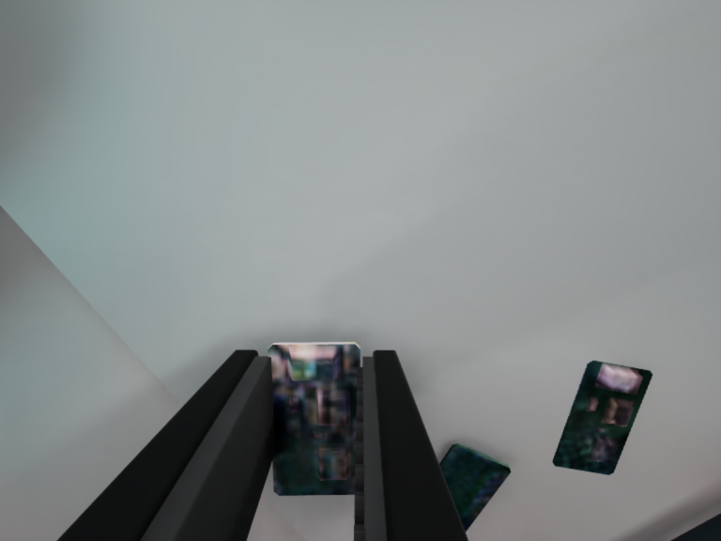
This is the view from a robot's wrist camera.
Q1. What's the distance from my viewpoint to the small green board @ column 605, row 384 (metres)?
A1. 0.092 m.

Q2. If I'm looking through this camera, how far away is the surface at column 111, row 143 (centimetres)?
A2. 8.1 cm.

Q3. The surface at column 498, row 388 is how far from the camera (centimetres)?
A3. 9.4 cm.

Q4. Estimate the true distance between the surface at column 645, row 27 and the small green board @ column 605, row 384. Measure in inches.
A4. 3.2 in.

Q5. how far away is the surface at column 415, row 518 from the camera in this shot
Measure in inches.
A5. 1.3 in.

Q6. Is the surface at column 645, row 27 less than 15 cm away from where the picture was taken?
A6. Yes.

